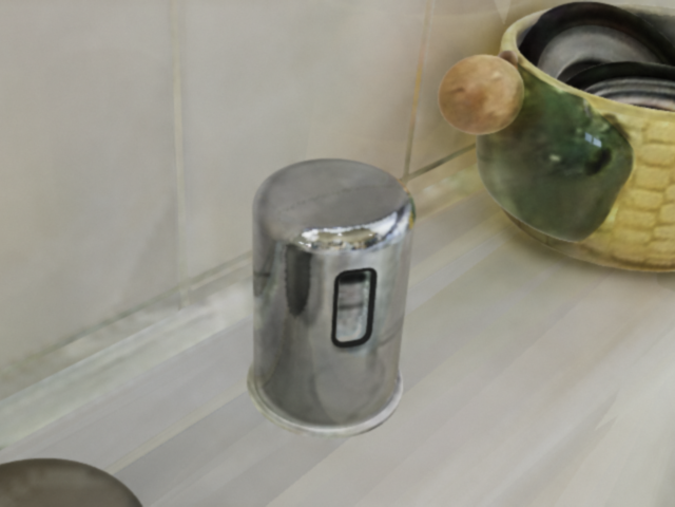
Distance (the silver air gap cap near column 319, row 381, the yellow green container near column 591, row 148) - 0.122 m
estimated 3D distance, the spot at column 533, row 295 to the spot at column 248, row 435 - 0.117 m
farther object (the spot at column 248, row 435 | the yellow green container near column 591, row 148) - the yellow green container near column 591, row 148
the spot at column 651, row 44 z-depth - 0.360 m
camera-to-silver air gap cap near column 319, row 381 distance - 0.232 m
the spot at column 493, row 194 depth - 0.326 m
the spot at column 533, row 295 observed depth - 0.303 m
measured depth of the spot at column 481, row 61 - 0.294 m
